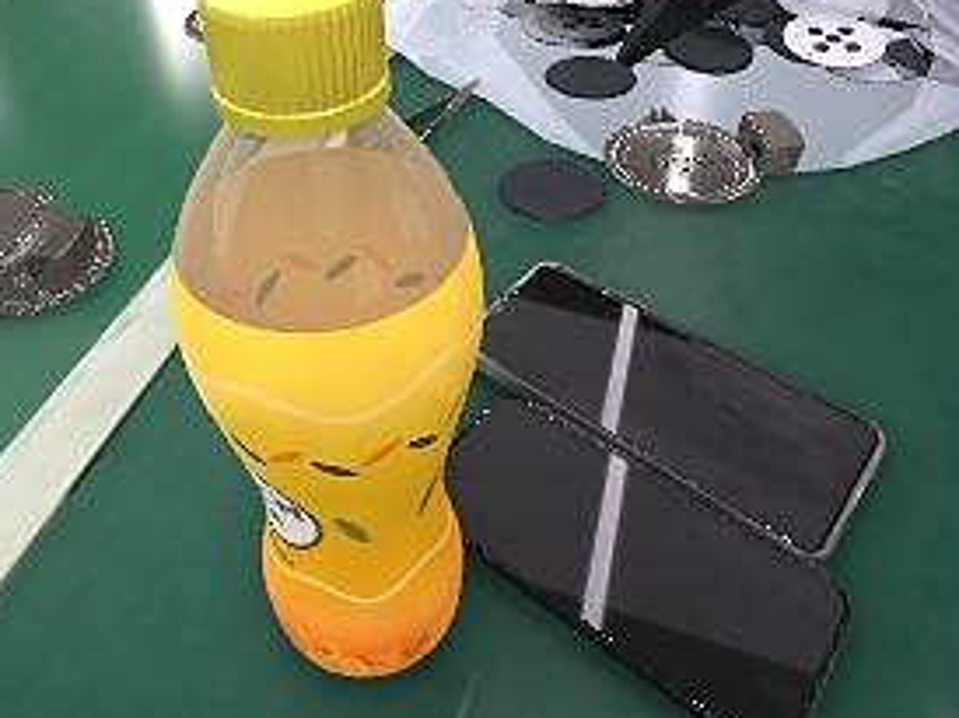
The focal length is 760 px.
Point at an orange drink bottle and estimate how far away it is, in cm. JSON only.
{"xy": [355, 274], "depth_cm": 13.6}
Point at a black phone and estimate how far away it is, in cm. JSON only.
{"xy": [729, 439], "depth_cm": 30.6}
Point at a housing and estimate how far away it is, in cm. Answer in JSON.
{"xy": [5, 288], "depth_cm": 42.7}
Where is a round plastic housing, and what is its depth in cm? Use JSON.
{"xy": [691, 162], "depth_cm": 45.8}
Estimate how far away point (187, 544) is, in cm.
29.7
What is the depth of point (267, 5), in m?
0.118
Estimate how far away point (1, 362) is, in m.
0.392
